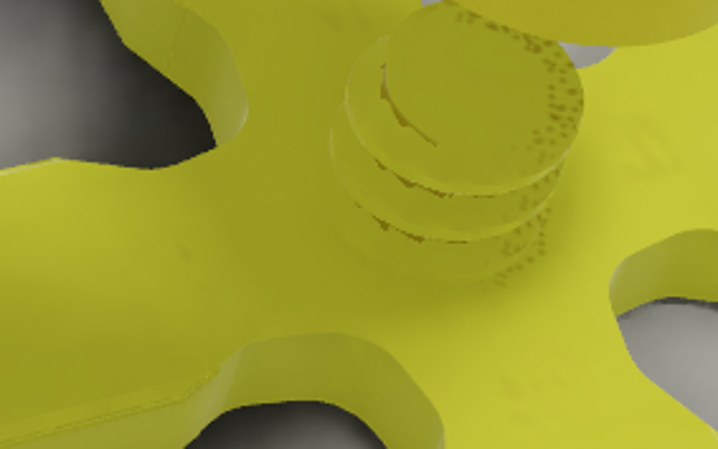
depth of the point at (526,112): 61.8 centimetres.
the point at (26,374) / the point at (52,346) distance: 0.4 centimetres.
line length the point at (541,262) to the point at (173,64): 4.4 centimetres.
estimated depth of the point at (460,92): 61.7 centimetres.
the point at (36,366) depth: 60.7 centimetres.
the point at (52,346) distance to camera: 60.8 centimetres.
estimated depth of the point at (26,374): 60.6 centimetres.
